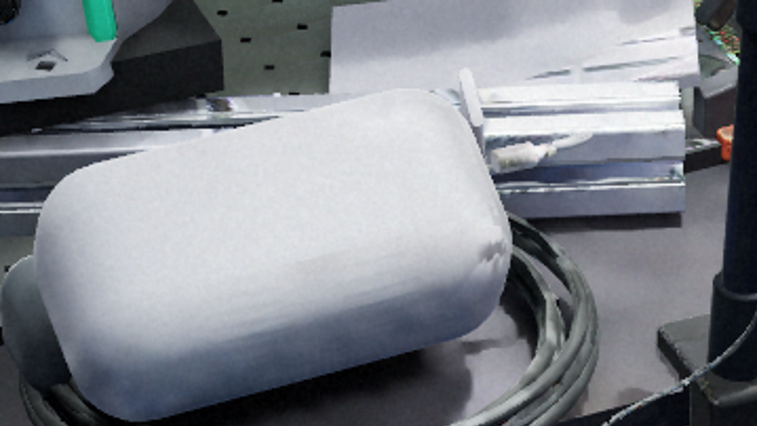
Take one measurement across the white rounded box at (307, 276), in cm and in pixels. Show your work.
Physical size ≈ 9.7 cm
Endpoints: (267, 120), (332, 372)
Size in the image = √((332 - 267)² + (372 - 120)²) = 260 px
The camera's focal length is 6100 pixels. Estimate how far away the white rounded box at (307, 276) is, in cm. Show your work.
Depth = focal length · physical size / size in the image = 6100 · 9.7 / 260 = 227.6 cm
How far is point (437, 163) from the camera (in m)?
2.276
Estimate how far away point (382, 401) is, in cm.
231.7
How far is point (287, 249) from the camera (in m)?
2.242
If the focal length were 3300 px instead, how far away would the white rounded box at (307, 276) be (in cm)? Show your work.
Depth = focal length · physical size / size in the image = 3300 · 9.7 / 260 = 123.1 cm
